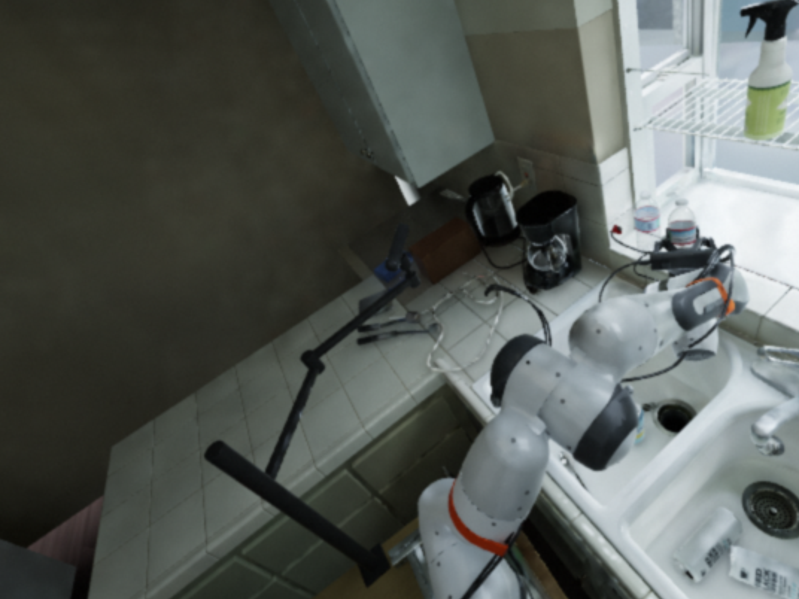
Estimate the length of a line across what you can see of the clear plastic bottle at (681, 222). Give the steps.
True size ≈ 9.9 cm
Endpoints: (681, 205), (681, 246)
Size in pixels = 246 − 205 = 41 px
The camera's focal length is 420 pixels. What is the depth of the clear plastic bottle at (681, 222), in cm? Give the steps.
Distance from the camera = focal length × true size / size in pixels = 420 × 9.9 / 41 = 101.4 cm
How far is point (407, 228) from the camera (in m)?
1.07
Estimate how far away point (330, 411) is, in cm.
124.8
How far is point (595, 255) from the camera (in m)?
1.34
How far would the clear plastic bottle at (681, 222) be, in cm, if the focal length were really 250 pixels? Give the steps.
Distance from the camera = focal length × true size / size in pixels = 250 × 9.9 / 41 = 60.4 cm
